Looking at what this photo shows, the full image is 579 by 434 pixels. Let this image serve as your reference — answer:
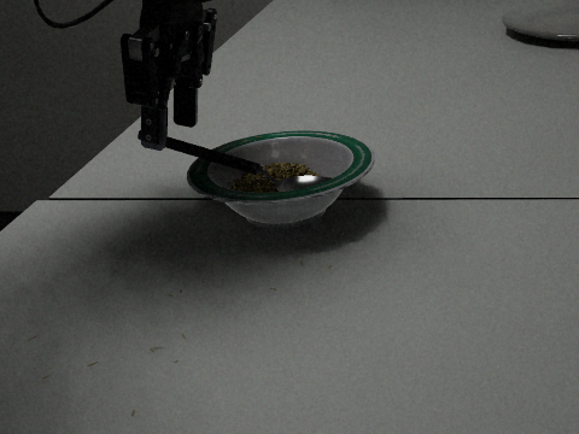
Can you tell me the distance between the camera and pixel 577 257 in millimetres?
601

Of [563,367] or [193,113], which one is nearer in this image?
[563,367]

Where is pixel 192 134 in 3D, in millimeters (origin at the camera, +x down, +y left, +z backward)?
(-98, 115, -948)

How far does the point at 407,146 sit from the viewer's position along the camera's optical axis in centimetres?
84.2

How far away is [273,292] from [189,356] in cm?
9.2

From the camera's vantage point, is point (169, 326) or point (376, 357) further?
point (169, 326)

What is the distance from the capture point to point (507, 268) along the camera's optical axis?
597 millimetres

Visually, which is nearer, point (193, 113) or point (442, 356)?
point (442, 356)

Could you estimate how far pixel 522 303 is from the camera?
0.552m

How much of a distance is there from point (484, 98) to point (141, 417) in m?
0.634

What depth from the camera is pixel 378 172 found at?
2.577 ft

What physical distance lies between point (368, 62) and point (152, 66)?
0.587 metres

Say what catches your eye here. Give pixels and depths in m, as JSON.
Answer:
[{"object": "metal spoon", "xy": [239, 163], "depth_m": 0.715}, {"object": "white bowl", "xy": [316, 156], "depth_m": 0.755}]

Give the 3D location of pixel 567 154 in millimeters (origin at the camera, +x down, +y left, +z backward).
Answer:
(-61, -272, -778)

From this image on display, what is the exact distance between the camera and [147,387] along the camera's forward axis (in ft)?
1.671

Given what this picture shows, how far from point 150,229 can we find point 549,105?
0.485 m

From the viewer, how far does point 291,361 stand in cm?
51.9

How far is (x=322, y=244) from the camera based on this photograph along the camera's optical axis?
2.173ft
